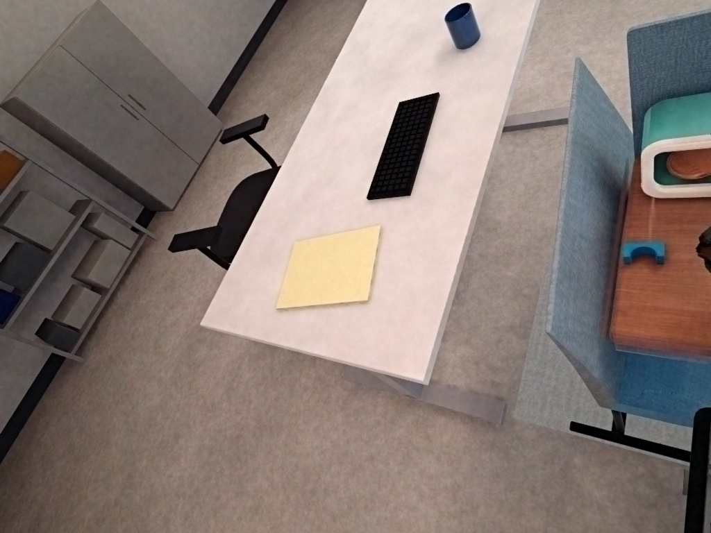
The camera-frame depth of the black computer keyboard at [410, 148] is one hundred fourteen centimetres.
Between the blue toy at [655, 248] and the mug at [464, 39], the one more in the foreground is the blue toy.
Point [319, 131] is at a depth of one hundred forty-seven centimetres.
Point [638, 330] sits seventy-one centimetres from the camera.
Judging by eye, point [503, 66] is one hundred fourteen centimetres from the camera.
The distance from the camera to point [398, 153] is one hundred seventeen centimetres.
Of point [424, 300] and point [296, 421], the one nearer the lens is point [424, 300].
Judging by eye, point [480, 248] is one hundred seventy-six centimetres from the camera.
